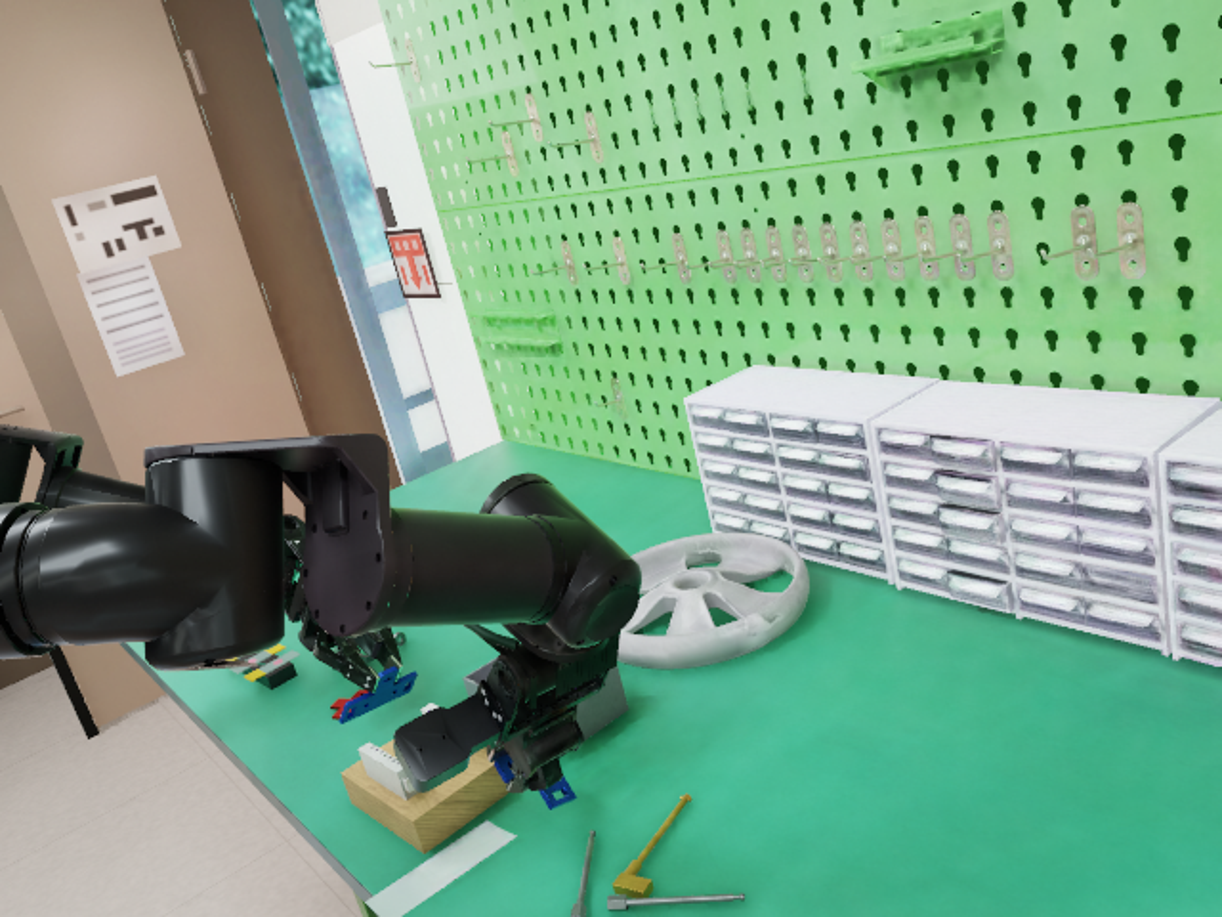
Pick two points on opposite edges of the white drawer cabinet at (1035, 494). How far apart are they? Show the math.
Actual size ≈ 32.7 cm
Edges: (876, 462), (1162, 521)
Apparent size = √((1162 - 876)² + (521 - 462)²) = 292 px
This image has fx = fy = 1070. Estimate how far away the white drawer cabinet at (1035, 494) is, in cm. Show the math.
Depth = focal length · actual size / apparent size = 1070 · 32.7 / 292 = 119.8 cm
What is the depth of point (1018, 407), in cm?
118.7
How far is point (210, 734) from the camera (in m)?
1.407
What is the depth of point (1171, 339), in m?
1.104
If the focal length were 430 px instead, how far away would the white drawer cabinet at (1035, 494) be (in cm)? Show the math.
Depth = focal length · actual size / apparent size = 430 · 32.7 / 292 = 48.2 cm
